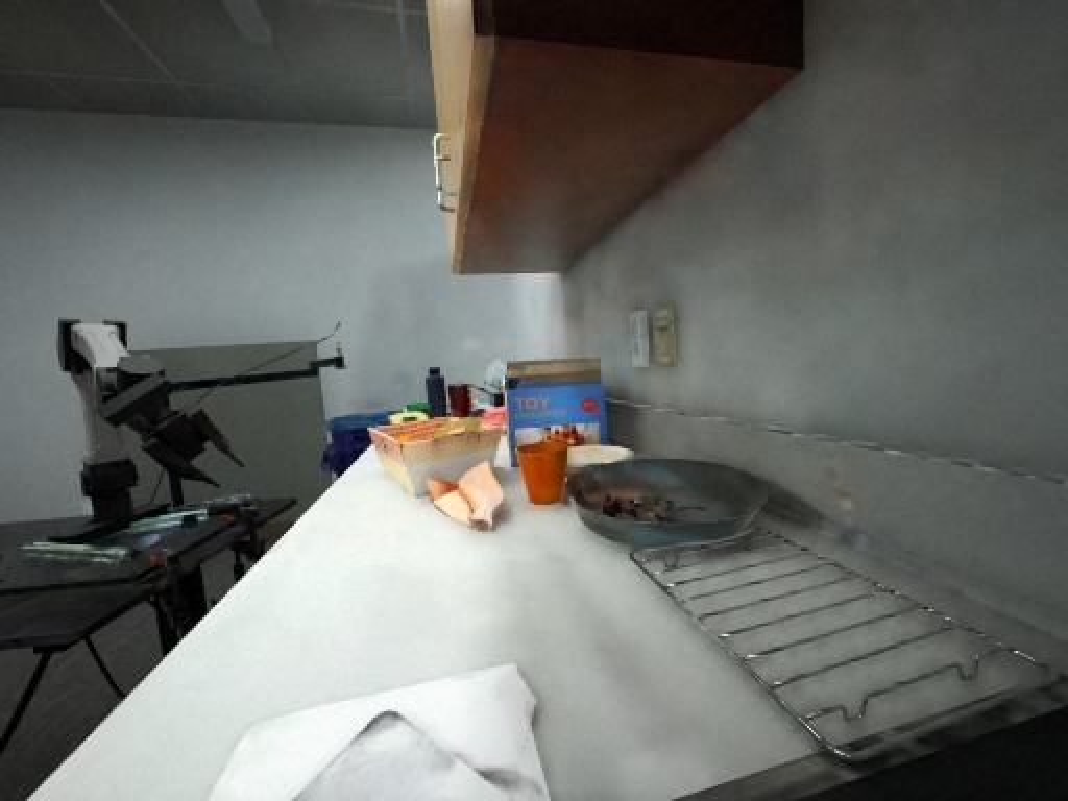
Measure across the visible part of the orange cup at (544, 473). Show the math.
Real size: about 6.3 cm
Edges: (521, 473), (565, 473)
Size in the image = 565 - 521 = 44 px
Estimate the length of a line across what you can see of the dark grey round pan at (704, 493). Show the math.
Real size: about 23.2 cm
Edges: (571, 502), (765, 502)
Size in the image = 765 - 571 = 194 px
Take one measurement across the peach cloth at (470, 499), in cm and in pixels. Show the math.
Real size: about 10.1 cm
Edges: (438, 510), (502, 490)
Size in the image = sqrt((502 - 438)^2 + (510 - 490)^2) = 67 px
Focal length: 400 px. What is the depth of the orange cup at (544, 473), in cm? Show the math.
Distance = focal length * real size / size in the image = 400 * 6.3 / 44 = 57.3 cm
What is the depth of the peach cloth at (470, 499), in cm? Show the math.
Distance = focal length * real size / size in the image = 400 * 10.1 / 67 = 60.3 cm
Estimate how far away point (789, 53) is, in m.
0.422
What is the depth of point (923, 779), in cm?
18.2
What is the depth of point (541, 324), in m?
1.617
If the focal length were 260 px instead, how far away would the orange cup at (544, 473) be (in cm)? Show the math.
Distance = focal length * real size / size in the image = 260 * 6.3 / 44 = 37.2 cm
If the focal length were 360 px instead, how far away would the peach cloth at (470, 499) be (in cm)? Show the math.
Distance = focal length * real size / size in the image = 360 * 10.1 / 67 = 54.3 cm
